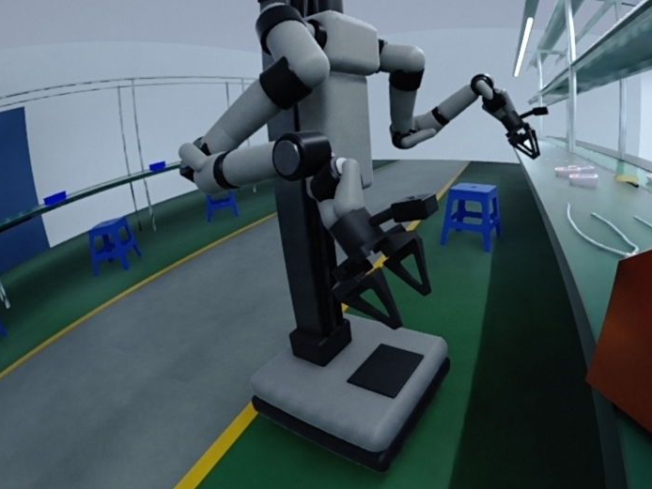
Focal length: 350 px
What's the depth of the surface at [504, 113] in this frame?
About 82.4 cm.
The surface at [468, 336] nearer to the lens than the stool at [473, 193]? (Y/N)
Y.
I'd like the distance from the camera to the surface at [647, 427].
About 10.3 cm.
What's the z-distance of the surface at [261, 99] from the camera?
About 56.3 cm.
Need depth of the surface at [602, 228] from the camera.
About 40.7 cm.
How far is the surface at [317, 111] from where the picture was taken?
About 69.2 cm.
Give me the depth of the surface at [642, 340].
About 11.2 cm.
